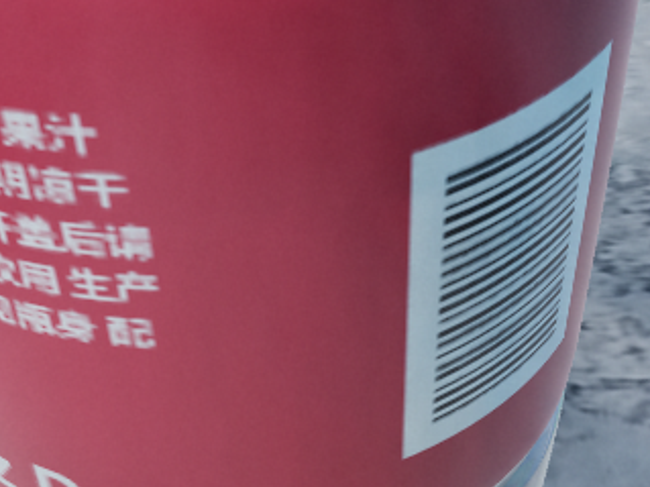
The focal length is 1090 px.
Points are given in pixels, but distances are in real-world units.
- Give an estimate of the distance between the spot at (x=98, y=133) and the spot at (x=25, y=164). Reply in plain English.
- About 0.6 cm.
- How far into the scene is the spot at (x=206, y=312), counting from the camera? Reply in plain English.
- Its depth is about 7.2 cm.
- How far is the spot at (x=398, y=485) beyond the spot at (x=98, y=133) as seen from the camera? Reply in plain English.
- Roughly 2.7 cm.
- depth of the spot at (x=125, y=437)
Reply in plain English.
- It's about 8.1 cm away.
- please estimate depth for the spot at (x=312, y=380)
Reply in plain English.
- About 7.7 cm.
